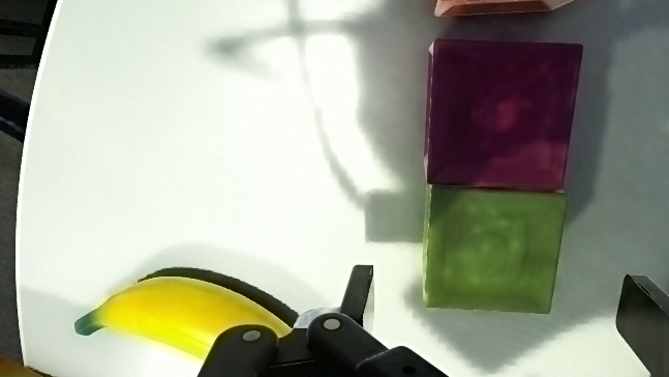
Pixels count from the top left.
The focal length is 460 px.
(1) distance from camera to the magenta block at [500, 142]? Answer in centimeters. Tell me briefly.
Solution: From the lens, the magenta block at [500, 142] is about 17.7cm away.
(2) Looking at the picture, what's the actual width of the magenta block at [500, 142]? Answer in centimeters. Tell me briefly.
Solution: The estimated width of the magenta block at [500, 142] is 5.5cm.
